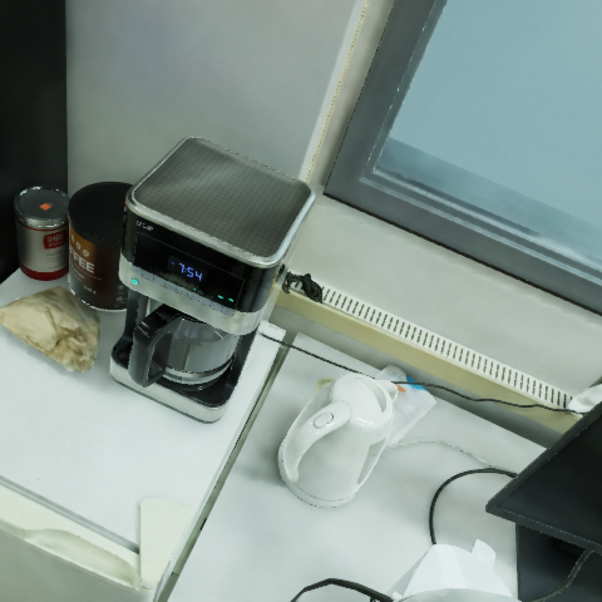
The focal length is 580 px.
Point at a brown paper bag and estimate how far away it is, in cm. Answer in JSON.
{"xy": [57, 329], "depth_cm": 90.6}
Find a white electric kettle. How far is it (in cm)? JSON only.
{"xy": [346, 457], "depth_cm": 90.6}
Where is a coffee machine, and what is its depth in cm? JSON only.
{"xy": [221, 271], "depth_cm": 69.2}
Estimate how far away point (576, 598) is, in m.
1.008
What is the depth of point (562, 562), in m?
1.049
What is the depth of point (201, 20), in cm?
83.2
